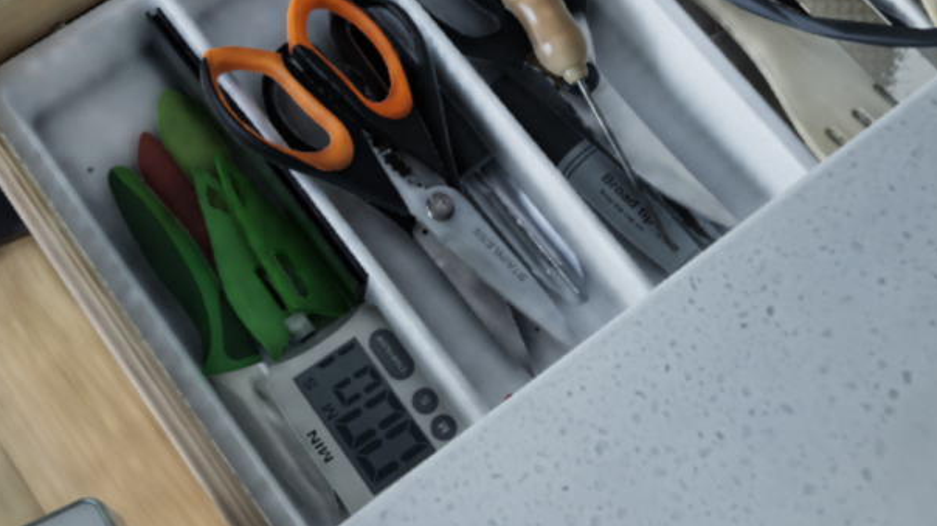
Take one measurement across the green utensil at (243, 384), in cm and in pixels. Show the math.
True size ≈ 18.5 cm
Endpoints: (124, 166), (313, 513)
Apparent size = sqrt((313 - 124)^2 + (513 - 166)^2) = 395 px
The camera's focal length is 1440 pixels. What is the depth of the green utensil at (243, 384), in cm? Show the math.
Distance from the camera = focal length * true size / apparent size = 1440 * 18.5 / 395 = 67.4 cm
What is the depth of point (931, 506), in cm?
49.5
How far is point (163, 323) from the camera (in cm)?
65.2
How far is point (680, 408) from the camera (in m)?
0.507
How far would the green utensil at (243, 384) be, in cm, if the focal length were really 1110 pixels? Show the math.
Distance from the camera = focal length * true size / apparent size = 1110 * 18.5 / 395 = 52.0 cm
